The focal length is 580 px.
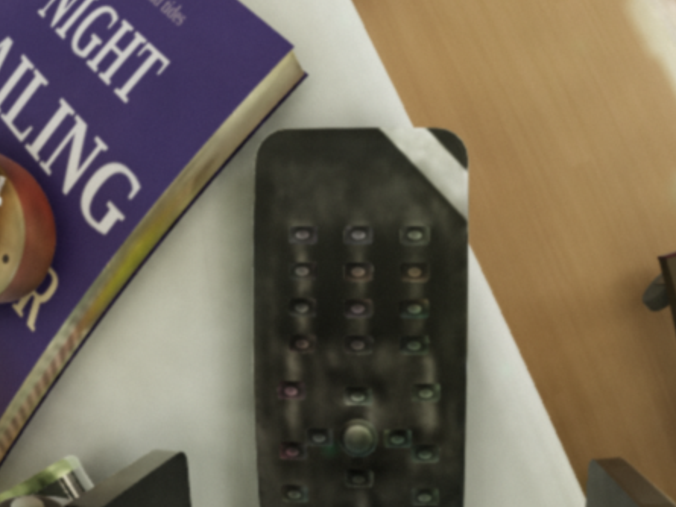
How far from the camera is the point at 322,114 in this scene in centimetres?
17.0

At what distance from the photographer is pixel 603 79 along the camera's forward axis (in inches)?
30.04

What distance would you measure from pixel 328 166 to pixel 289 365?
5.1 centimetres

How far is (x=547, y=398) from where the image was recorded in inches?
29.88

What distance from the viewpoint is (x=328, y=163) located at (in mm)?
145

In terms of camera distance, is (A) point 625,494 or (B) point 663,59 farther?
(B) point 663,59

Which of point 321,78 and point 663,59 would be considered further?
point 663,59

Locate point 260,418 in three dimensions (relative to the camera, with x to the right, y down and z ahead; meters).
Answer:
(-0.021, 0.042, 0.146)

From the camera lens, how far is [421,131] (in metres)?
0.143

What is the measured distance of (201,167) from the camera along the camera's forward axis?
0.161 metres

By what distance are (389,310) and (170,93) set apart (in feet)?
0.268

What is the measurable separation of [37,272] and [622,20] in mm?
875

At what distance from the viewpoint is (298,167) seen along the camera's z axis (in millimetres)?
146

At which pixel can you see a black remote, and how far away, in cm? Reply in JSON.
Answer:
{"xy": [397, 497], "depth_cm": 14.1}

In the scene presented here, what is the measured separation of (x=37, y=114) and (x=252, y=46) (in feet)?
0.225

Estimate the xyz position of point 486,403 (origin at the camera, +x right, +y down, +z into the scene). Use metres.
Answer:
(0.042, 0.044, 0.162)

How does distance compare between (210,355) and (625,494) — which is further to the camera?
(210,355)

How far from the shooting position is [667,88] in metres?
0.750
